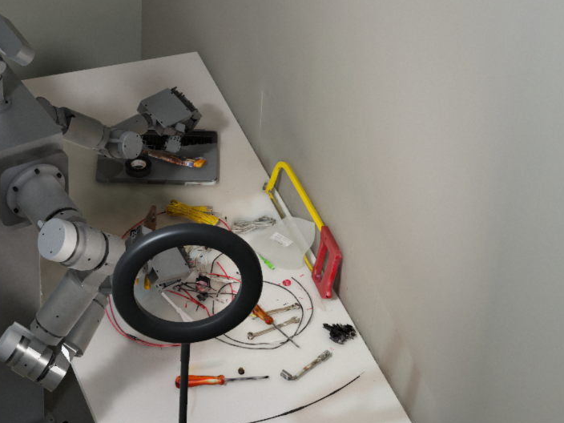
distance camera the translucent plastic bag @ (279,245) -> 4.67 meters
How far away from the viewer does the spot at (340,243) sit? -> 4.50 meters
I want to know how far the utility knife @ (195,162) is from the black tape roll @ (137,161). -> 0.15 meters
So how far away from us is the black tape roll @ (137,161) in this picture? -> 4.87 meters
